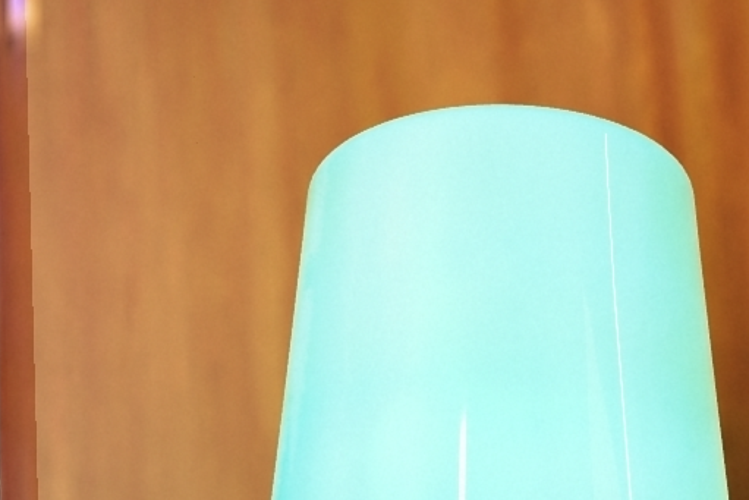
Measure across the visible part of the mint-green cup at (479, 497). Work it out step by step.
Actual size ~ 4.0 cm
Opposite edges: (271, 497), (728, 497)
Apparent size = 728 - 271 = 457 px
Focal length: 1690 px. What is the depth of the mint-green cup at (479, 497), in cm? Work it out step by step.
Distance = focal length * actual size / apparent size = 1690 * 4.0 / 457 = 14.8 cm
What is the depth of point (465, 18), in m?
0.235
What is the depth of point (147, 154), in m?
0.230
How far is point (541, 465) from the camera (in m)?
0.138
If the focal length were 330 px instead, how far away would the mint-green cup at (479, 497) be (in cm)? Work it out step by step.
Distance = focal length * actual size / apparent size = 330 * 4.0 / 457 = 2.9 cm
